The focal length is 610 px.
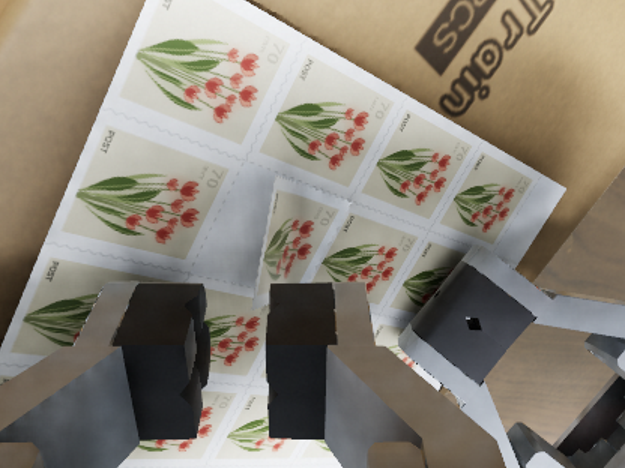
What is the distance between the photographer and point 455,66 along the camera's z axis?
120 millimetres

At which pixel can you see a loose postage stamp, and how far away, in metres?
(310, 210), 0.113 metres

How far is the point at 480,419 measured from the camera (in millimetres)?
130

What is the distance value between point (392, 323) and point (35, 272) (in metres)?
0.080

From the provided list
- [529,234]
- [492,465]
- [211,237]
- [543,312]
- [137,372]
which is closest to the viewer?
[492,465]

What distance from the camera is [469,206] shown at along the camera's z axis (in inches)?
5.39

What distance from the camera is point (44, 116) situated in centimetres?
9.1

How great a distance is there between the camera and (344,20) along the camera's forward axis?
0.105 m

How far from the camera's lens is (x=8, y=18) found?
0.085 meters

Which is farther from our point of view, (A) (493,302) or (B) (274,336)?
(A) (493,302)

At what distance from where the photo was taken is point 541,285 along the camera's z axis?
0.978 ft

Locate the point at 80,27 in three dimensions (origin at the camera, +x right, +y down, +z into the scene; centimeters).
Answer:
(-3.3, -3.0, 8.8)

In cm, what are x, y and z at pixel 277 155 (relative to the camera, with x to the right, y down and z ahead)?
(-0.6, -1.3, 10.4)

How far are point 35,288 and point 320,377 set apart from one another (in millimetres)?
46

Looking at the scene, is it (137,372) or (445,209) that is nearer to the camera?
(137,372)

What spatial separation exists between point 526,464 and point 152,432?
0.266 ft

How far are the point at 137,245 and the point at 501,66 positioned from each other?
8.0 centimetres

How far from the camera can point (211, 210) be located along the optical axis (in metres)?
0.103
